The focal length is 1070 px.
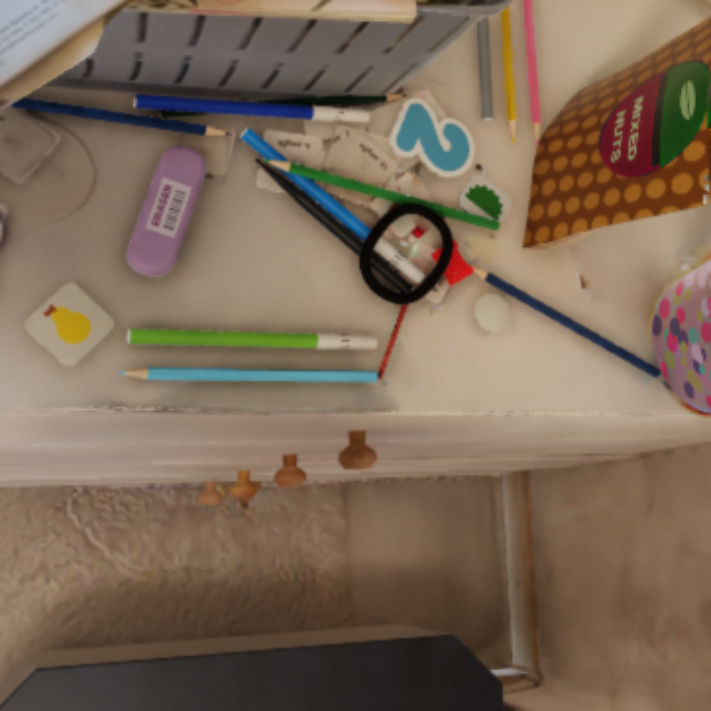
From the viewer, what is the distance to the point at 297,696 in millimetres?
1311

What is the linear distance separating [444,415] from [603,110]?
0.779ft

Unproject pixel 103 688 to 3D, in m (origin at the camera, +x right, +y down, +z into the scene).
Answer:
(-0.268, 0.354, 1.253)

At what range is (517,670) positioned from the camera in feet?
5.328

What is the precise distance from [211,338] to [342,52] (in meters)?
0.192

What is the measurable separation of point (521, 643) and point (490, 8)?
1235 millimetres

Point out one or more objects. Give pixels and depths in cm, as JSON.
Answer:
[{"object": "nut bag", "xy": [672, 146], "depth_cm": 62.4}]

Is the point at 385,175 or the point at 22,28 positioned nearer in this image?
the point at 22,28

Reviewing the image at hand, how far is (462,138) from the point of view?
0.748 m

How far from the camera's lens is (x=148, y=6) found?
51.1 centimetres

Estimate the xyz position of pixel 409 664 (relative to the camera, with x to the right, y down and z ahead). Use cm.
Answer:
(6.9, 36.8, 135.5)

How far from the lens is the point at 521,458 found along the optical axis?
3.913ft

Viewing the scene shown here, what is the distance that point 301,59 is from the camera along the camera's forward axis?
2.130 ft

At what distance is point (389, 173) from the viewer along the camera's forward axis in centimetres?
72.7

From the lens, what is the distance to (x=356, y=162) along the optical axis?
72.1 cm

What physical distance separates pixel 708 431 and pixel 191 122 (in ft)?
1.770
